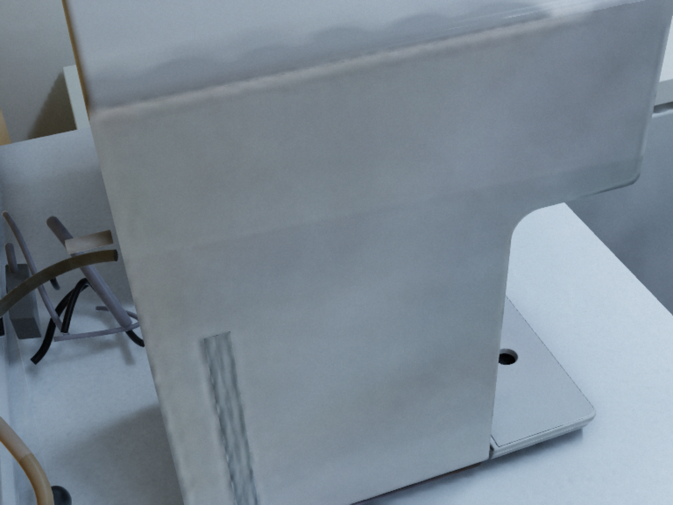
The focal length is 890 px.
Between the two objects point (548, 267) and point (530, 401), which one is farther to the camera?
point (548, 267)

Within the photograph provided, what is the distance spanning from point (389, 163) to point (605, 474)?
35.8 centimetres

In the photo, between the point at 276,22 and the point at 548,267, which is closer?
the point at 276,22

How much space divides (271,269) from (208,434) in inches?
5.28

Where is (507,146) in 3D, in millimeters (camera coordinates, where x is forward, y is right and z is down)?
(520, 100, -62)

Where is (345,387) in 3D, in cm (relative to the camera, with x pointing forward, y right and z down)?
(59.7, 0.6, 9.1)

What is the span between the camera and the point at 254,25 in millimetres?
471

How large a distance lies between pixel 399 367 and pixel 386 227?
0.122 metres

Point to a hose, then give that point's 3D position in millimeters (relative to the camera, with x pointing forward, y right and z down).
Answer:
(37, 280), at (627, -211, 19)

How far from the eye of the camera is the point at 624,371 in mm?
791

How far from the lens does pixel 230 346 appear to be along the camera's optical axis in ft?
1.767

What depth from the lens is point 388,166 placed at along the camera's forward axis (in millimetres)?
499

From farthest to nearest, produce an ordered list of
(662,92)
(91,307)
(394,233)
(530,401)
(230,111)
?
(662,92) > (91,307) > (530,401) > (394,233) > (230,111)

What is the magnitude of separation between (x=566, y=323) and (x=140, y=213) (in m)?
0.504

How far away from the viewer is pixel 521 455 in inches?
28.52

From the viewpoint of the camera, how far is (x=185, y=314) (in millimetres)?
513

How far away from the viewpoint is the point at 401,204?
0.519 metres

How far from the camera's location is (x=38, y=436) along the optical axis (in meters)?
0.762
